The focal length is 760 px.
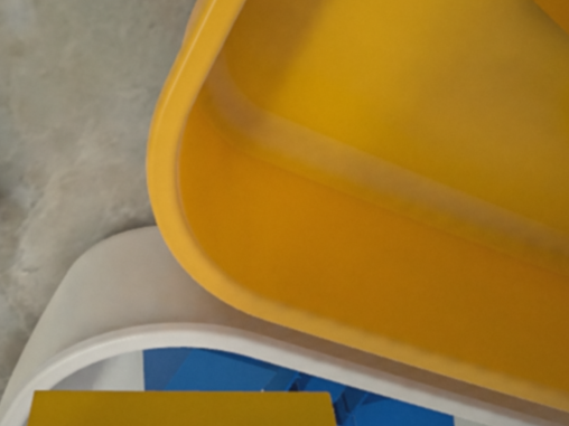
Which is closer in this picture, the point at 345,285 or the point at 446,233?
the point at 345,285

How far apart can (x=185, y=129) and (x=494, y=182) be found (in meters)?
0.116

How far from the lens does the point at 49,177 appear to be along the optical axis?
9.25 inches

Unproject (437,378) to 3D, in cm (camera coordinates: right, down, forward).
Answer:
(4.7, 5.1, 24.2)

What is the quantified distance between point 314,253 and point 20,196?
97mm

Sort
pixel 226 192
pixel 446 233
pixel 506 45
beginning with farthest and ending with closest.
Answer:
pixel 446 233 → pixel 506 45 → pixel 226 192

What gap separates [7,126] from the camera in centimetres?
22.2

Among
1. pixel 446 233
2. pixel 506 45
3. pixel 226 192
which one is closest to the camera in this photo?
pixel 226 192

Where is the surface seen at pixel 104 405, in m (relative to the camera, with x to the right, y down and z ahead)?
(-0.023, 0.024, 0.093)

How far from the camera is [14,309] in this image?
0.875 feet

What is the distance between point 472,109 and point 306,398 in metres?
0.164

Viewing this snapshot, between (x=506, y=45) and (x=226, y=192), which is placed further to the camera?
(x=506, y=45)

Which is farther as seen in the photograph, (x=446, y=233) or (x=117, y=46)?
(x=446, y=233)

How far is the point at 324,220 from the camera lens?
228 millimetres

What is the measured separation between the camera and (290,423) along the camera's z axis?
0.094 metres

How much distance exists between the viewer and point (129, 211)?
0.816 ft

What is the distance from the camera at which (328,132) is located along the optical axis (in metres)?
0.240

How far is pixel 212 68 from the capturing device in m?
0.218

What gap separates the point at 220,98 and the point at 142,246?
5.1 cm

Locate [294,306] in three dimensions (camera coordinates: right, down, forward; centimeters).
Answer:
(0.2, 2.4, 19.4)

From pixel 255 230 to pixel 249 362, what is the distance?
0.064 m

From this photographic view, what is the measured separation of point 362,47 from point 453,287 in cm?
7.8

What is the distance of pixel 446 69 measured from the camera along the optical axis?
0.233 meters
